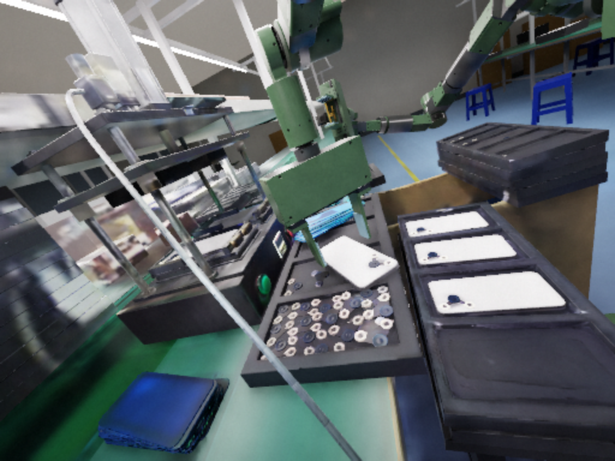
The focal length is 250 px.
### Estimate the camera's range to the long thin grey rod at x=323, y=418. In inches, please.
approx. 7.2 inches

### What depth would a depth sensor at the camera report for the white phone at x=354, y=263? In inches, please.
approx. 15.7 inches

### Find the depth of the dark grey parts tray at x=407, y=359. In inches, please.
approx. 9.5 inches

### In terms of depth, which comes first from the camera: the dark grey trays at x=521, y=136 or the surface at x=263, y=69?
the dark grey trays at x=521, y=136

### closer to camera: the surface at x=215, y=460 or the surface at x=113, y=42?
the surface at x=215, y=460

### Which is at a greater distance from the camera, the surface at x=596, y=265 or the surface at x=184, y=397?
the surface at x=596, y=265

